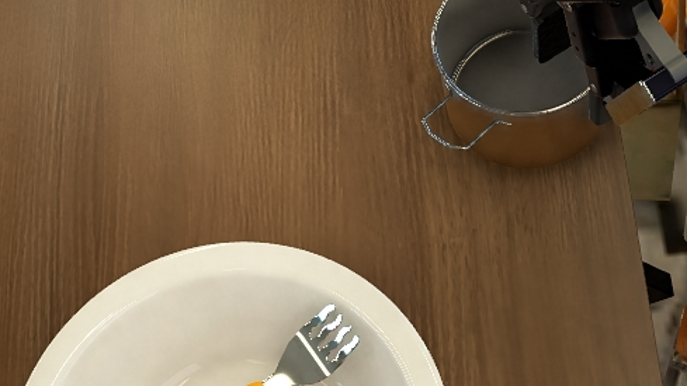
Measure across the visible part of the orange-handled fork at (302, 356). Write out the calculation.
Physical size ≈ 2.5 cm
Endpoints: (288, 342), (324, 378)
Size in pixels = √((324 - 288)² + (378 - 342)²) = 51 px
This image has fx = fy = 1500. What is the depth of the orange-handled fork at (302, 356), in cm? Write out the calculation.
Distance = focal length × physical size / size in pixels = 1500 × 2.5 / 51 = 73.5 cm
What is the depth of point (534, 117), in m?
0.74
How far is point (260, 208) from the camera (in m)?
0.80
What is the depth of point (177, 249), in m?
0.80
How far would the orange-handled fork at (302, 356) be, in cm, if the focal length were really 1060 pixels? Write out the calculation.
Distance = focal length × physical size / size in pixels = 1060 × 2.5 / 51 = 52.0 cm
